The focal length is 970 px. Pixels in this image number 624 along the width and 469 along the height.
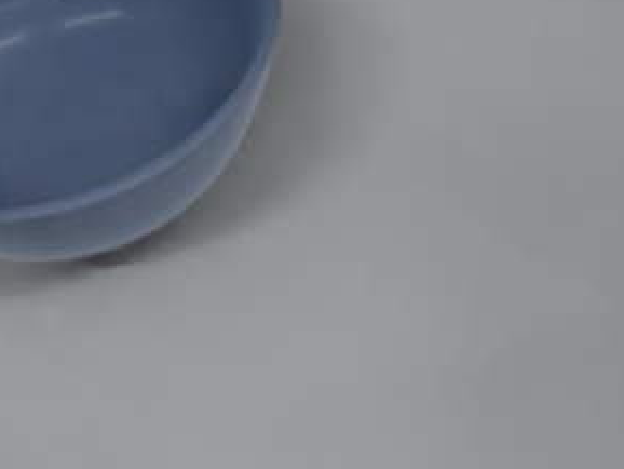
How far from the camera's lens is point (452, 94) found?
0.310 meters

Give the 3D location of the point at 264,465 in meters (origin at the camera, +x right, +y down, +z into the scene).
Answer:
(-0.012, 0.058, 0.245)

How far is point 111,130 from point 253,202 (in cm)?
5.2

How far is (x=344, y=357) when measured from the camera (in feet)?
0.856

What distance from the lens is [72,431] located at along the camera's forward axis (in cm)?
25.3

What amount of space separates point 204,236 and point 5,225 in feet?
0.242

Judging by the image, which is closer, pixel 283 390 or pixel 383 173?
pixel 283 390

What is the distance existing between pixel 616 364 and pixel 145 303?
12.7 centimetres

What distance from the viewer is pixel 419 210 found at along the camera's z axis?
0.286m

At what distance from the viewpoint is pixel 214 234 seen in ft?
0.936

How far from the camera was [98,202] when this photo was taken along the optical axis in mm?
223

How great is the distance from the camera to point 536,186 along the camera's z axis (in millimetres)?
288

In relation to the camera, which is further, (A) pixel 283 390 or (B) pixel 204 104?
(B) pixel 204 104

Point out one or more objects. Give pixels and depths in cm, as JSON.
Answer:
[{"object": "blue bowl", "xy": [134, 87], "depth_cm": 31.1}]

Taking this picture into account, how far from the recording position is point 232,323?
26.9 centimetres

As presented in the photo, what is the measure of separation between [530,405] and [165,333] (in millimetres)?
99

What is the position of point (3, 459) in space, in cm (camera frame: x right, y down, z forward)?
(-8.1, 5.9, 25.0)

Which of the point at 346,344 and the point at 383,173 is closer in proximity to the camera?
the point at 346,344
